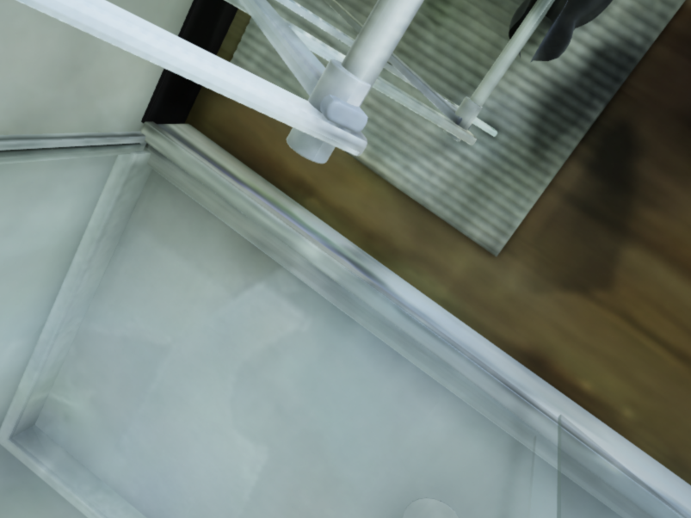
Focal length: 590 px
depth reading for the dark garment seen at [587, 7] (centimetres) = 66.2
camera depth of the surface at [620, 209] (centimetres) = 84.8
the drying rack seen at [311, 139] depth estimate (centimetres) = 24.2
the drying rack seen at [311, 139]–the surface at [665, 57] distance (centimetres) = 74.6
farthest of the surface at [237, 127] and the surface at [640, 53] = surface at [237, 127]
